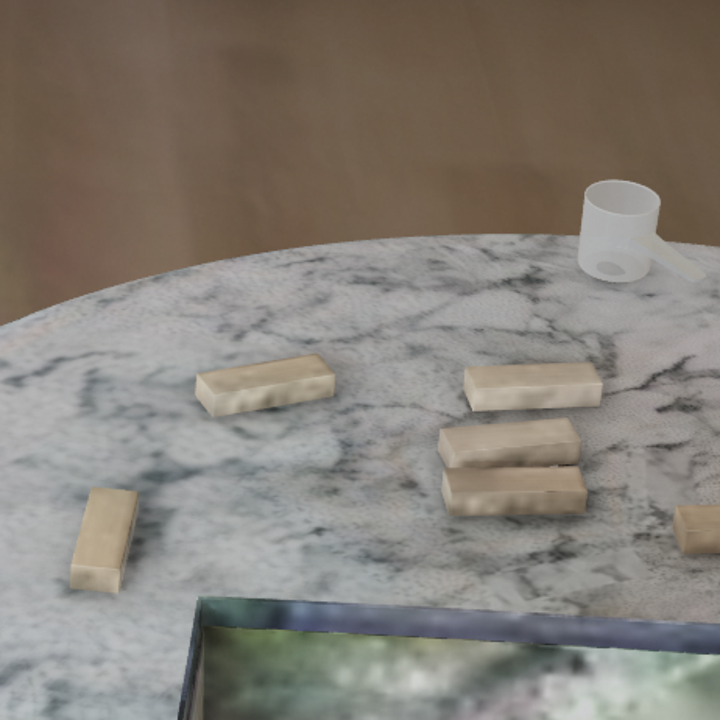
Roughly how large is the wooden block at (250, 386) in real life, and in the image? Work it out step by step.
True size ≈ 7.9 cm
Opposite edges: (196, 396), (334, 372)
Size in pixels = sqrt((334 - 196)^2 + (396 - 372)^2) = 140 px
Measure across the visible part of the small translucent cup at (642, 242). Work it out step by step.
True size ≈ 5.7 cm
Opposite edges: (642, 185), (642, 277)
Size in pixels = 277 - 185 = 92 px
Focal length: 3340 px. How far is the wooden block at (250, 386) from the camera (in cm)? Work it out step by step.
Depth = focal length * true size / size in pixels = 3340 * 7.9 / 140 = 188.5 cm
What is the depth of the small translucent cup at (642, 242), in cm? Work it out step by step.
Depth = focal length * true size / size in pixels = 3340 * 5.7 / 92 = 206.9 cm
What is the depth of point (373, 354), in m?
1.937
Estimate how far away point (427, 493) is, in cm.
181.1
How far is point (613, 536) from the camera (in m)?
1.788
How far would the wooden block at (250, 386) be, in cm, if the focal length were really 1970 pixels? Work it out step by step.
Depth = focal length * true size / size in pixels = 1970 * 7.9 / 140 = 111.2 cm
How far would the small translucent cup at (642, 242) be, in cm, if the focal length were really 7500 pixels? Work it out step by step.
Depth = focal length * true size / size in pixels = 7500 * 5.7 / 92 = 464.7 cm
